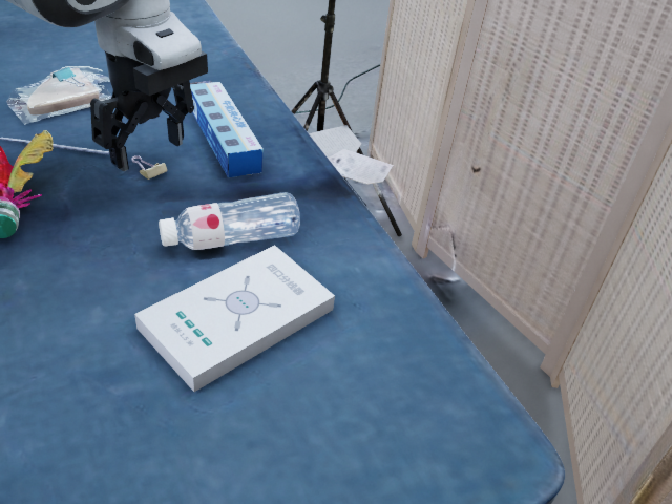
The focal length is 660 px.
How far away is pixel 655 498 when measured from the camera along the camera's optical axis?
3.573 feet

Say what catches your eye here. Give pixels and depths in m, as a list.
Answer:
- tan package [29,108]: 0.991 m
- blue cookie box [212,117]: 0.985 m
- white box [221,324]: 0.699 m
- black tripod [322,90]: 1.985 m
- colourful feather shuttlecock [7,210]: 0.787 m
- papers [366,175]: 1.473 m

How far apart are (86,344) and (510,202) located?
46.74 inches

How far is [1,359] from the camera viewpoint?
2.193ft

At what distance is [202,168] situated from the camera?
37.61 inches

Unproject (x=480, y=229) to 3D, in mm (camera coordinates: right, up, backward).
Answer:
(385, 60, -1752)

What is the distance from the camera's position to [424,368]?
2.336ft

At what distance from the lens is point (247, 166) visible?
941 mm

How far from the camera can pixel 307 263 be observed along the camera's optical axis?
32.36 inches

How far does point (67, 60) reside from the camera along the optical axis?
3.831 feet

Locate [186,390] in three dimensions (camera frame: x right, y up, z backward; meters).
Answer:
(-0.151, -0.139, -0.662)

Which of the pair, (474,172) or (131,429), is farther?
(474,172)

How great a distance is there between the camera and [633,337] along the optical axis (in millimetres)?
1241

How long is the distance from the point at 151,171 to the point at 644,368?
2.980 feet

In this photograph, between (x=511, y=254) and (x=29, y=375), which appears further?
(x=511, y=254)

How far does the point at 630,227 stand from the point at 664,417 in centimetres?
42.0

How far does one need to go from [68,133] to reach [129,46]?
296 mm

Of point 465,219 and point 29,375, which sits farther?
point 465,219
